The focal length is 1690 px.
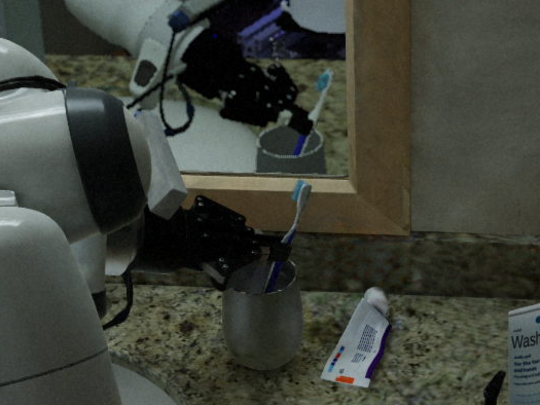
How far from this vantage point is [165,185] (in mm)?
1618

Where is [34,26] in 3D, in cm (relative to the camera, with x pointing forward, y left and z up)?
(181.5, 25.3, 18.9)

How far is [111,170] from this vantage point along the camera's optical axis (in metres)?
1.145

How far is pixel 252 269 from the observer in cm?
172.4

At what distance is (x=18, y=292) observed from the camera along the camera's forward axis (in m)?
1.063

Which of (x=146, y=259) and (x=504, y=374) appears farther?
(x=146, y=259)

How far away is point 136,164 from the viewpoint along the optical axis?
115.8 cm

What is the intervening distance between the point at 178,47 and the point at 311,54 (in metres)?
0.142

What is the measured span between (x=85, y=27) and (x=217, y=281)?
32.4cm

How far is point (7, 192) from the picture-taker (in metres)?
1.131

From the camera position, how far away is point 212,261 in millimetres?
1704

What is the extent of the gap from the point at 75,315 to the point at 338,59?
30.26 inches

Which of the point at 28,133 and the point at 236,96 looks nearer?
the point at 28,133

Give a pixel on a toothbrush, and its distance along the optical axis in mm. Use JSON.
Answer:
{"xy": [301, 192], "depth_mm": 1732}

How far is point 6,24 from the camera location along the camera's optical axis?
1.818 metres

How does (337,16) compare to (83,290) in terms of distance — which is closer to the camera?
(83,290)

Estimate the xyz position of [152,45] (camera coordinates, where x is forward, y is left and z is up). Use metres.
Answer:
(1.810, 0.125, 0.168)

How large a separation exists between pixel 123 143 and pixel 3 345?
17.3 cm
